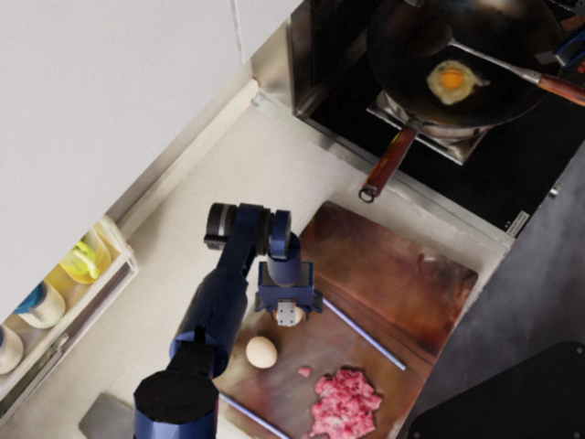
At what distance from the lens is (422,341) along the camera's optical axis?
126.5cm

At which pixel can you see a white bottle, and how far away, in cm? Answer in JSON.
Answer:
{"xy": [48, 313], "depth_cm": 116.3}

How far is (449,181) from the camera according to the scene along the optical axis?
143.4 cm

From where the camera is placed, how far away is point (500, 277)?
7.137 ft

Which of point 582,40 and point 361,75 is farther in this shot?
point 361,75

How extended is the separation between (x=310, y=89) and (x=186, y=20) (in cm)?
97.8

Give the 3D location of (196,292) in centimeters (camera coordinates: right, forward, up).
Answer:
(-10.2, 79.6, -7.8)

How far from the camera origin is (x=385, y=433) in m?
1.204

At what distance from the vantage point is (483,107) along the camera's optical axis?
139.2cm

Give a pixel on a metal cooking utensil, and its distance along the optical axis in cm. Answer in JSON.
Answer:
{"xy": [425, 37], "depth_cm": 140.9}

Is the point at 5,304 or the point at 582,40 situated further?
the point at 582,40

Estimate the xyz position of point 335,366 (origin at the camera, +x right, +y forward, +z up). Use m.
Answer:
(0.072, 1.252, -0.247)

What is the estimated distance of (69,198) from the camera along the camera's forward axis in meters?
0.528

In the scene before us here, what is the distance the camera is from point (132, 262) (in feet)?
4.209

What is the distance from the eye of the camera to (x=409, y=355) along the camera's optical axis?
4.121ft

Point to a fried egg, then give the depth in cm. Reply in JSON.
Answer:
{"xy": [451, 81], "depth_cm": 142.4}

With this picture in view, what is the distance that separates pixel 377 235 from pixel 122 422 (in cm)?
55.0

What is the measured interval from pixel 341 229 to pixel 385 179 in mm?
190

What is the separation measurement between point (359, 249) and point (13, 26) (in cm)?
99.6

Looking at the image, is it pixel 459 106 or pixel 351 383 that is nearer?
pixel 351 383
